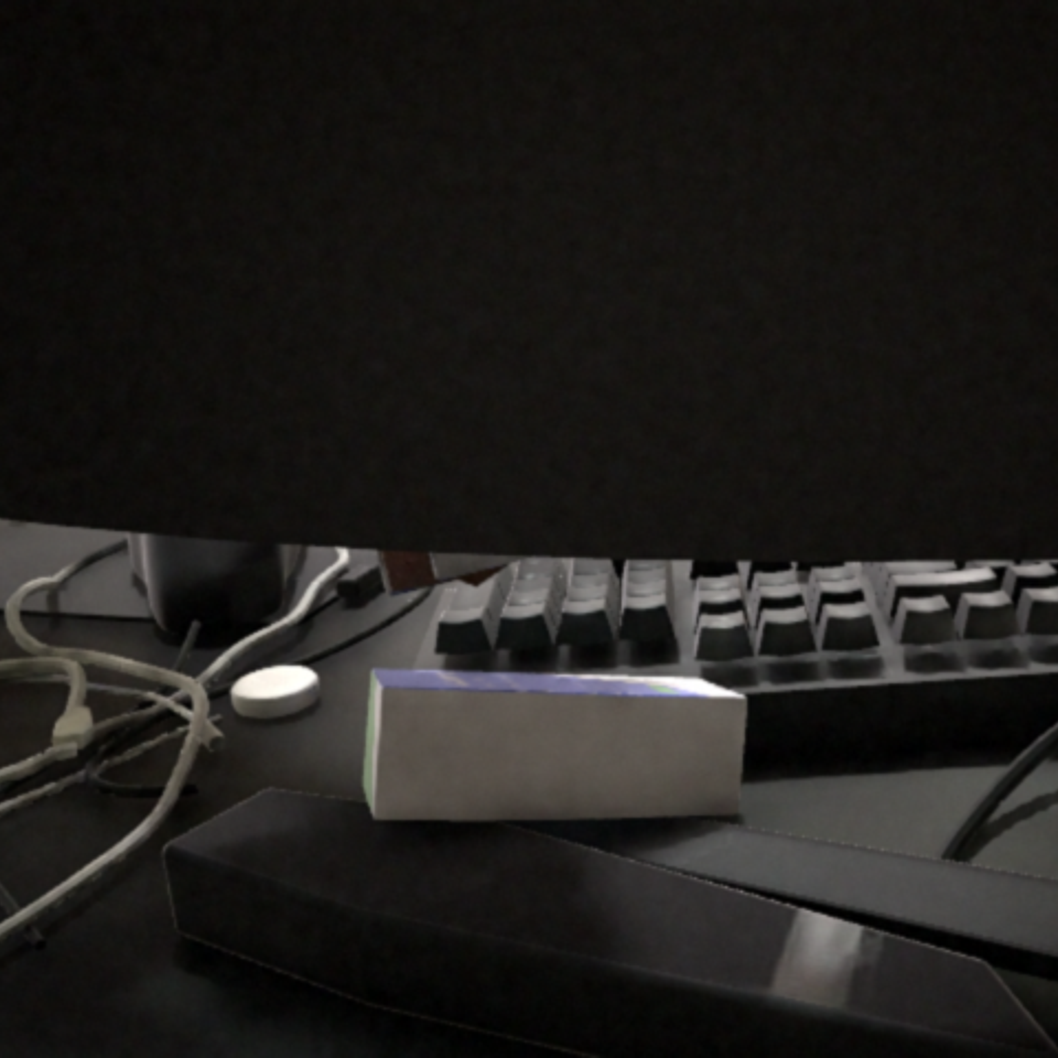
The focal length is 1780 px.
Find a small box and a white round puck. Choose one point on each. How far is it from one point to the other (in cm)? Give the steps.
Small box: at (613, 743), depth ~ 45.7 cm
White round puck: at (298, 686), depth ~ 58.4 cm
Difference across the image ~ 11.2 cm
Depth difference = 58.4 - 45.7 = 12.7 cm
Total distance = sqrt(difference across the image**2 + depth difference**2) = sqrt(11.2**2 + 12.7**2) = 16.9 cm
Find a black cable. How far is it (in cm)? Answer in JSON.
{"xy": [104, 785], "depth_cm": 52.8}
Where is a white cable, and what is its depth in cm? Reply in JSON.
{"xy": [42, 904], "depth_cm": 46.2}
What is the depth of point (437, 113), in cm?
30.9
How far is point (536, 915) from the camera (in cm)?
40.7
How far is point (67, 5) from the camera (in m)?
0.322
